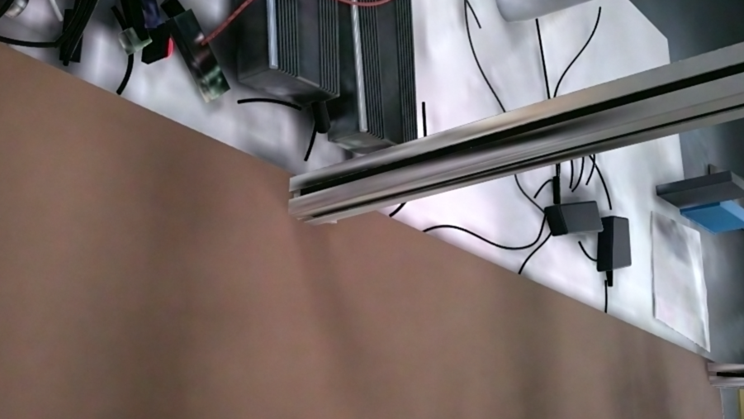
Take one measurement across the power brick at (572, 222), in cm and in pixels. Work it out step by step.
Physical size ≈ 4.9 cm
Edges: (571, 202), (574, 235)
Apparent size = √((574 - 571)² + (235 - 202)²) = 33 px
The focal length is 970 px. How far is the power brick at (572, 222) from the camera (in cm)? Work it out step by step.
Depth = focal length · physical size / apparent size = 970 · 4.9 / 33 = 144.0 cm
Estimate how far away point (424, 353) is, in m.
1.076
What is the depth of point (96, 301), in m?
0.744
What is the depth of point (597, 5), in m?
1.784
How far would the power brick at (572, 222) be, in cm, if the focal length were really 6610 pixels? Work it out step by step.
Depth = focal length · physical size / apparent size = 6610 · 4.9 / 33 = 981.5 cm
